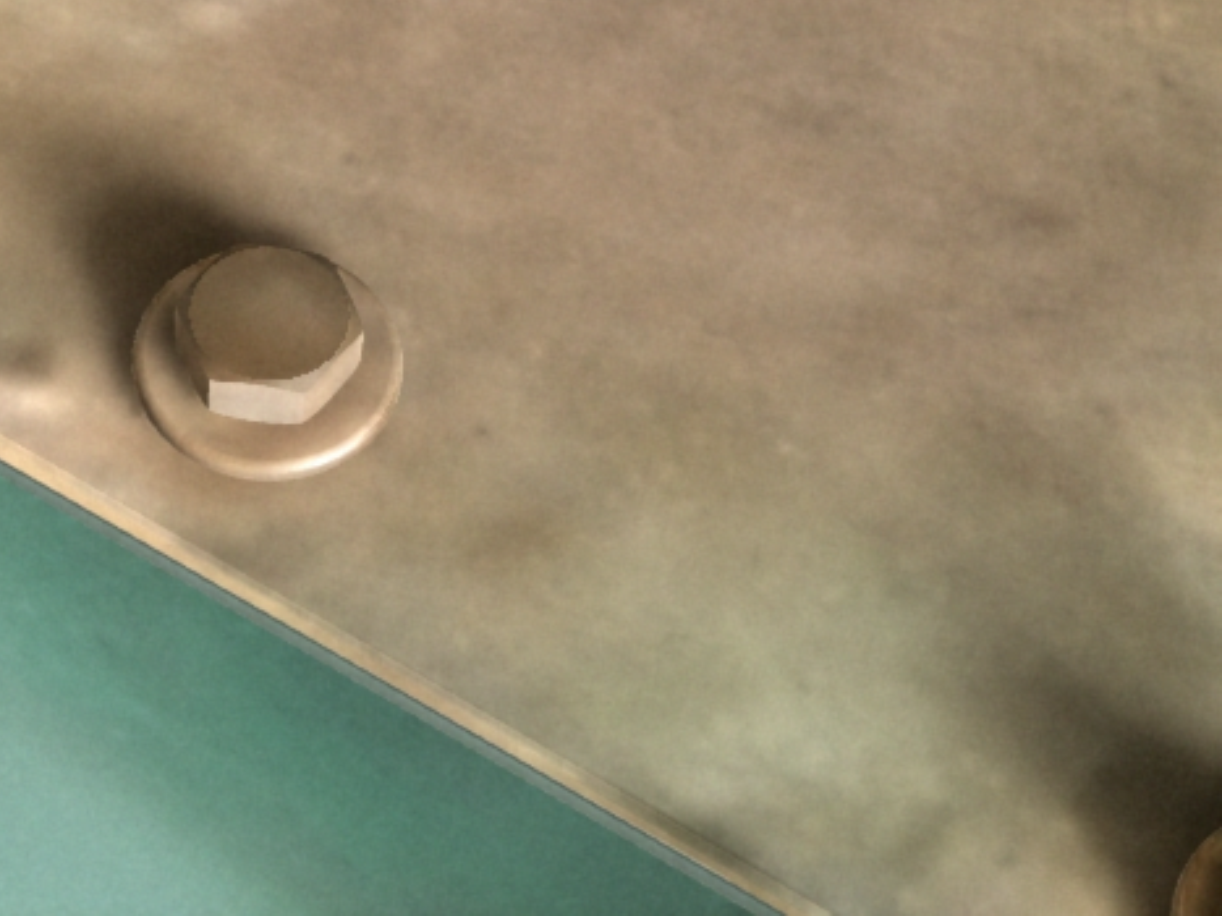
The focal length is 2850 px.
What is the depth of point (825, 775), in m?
0.235
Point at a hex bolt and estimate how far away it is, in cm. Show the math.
Position in the image: (262, 317)
Edges: (175, 333), (363, 333)
Size in pixels = 363 - 175 = 188 px
True size ≈ 1.6 cm
Distance from the camera = focal length * true size / size in pixels = 2850 * 1.6 / 188 = 24.3 cm
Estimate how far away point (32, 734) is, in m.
0.419
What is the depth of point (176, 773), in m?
0.400
